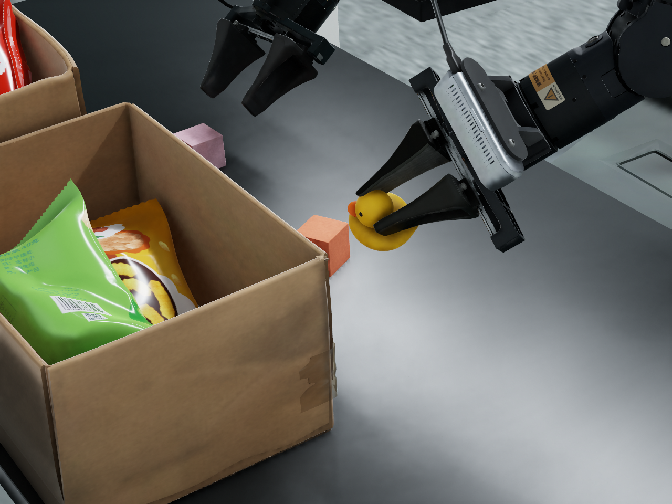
Query: Which has the larger distance to the camera, point (444, 292) or point (108, 97)? Return JSON.
Result: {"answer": "point (108, 97)"}
Query: Which has the larger distance to the camera, point (606, 198) or point (354, 438)? Return JSON.
Result: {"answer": "point (606, 198)"}
Query: Which has the larger distance to the camera, point (205, 130) or point (490, 159)? Return JSON.
Result: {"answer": "point (205, 130)"}
Query: Say whether point (473, 122) is located less than 200 cm from the camera that shot this. Return JSON.
Result: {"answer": true}
Query: Point (490, 159) to point (108, 97), how far (cm)? Return JSON.
Result: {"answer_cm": 70}
